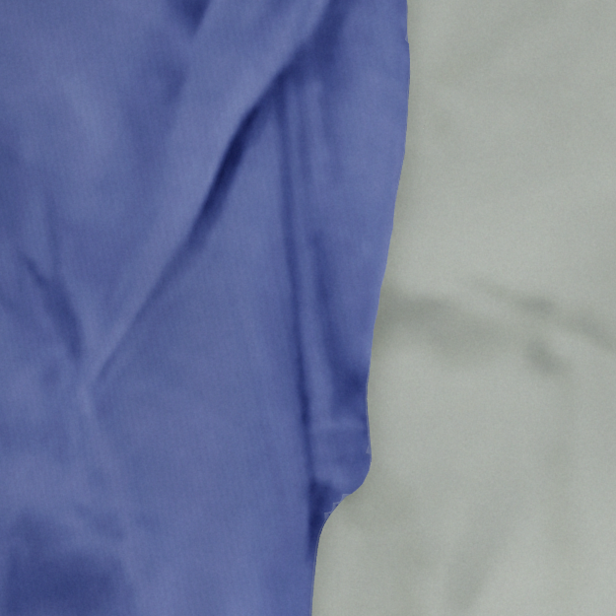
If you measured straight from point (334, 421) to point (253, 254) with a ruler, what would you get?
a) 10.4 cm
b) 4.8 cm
b
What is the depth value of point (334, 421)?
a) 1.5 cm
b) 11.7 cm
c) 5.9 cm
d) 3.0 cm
b
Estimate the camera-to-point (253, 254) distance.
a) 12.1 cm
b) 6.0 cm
a
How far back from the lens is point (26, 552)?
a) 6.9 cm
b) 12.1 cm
b
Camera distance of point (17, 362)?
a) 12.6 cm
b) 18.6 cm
a
